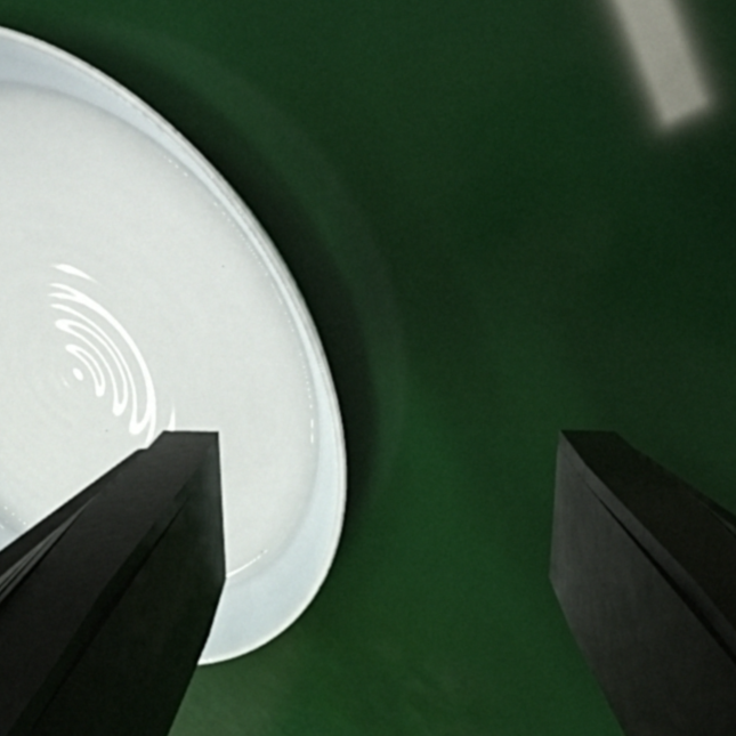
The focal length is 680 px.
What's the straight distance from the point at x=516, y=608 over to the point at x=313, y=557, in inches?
About 2 inches
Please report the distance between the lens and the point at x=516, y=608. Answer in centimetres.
About 18 centimetres
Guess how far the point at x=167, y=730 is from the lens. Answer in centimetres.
About 7 centimetres
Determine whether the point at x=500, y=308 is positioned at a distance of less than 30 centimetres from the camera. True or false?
True
